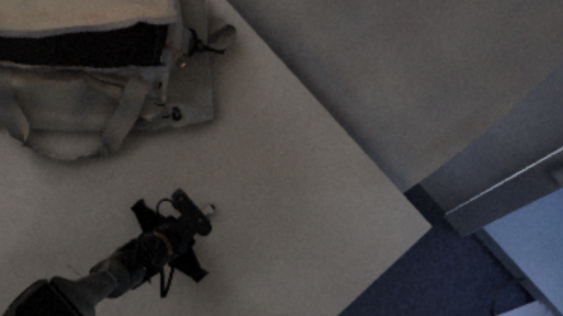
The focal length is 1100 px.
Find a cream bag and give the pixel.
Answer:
(35, 53)

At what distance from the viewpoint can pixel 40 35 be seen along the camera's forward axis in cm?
166.2

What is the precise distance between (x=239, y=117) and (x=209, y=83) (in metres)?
0.083

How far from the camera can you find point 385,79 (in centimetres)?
179.6

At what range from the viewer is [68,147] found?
1843 mm

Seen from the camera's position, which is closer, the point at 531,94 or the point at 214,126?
the point at 214,126

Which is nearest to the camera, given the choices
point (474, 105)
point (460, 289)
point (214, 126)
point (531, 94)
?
point (474, 105)

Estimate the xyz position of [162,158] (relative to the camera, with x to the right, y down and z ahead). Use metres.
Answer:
(-0.204, 0.000, 1.874)

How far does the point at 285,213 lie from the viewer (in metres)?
1.895

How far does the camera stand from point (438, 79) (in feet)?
5.485

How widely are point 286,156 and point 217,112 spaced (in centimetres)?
14.4

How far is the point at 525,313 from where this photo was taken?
8.942ft

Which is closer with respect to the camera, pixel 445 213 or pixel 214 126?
pixel 214 126

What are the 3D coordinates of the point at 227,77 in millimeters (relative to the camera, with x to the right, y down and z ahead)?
(-95, -142, 1936)

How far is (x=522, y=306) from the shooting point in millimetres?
2729

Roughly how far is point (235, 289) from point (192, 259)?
12.1cm

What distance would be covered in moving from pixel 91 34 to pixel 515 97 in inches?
29.63

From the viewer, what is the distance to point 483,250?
9.073 ft
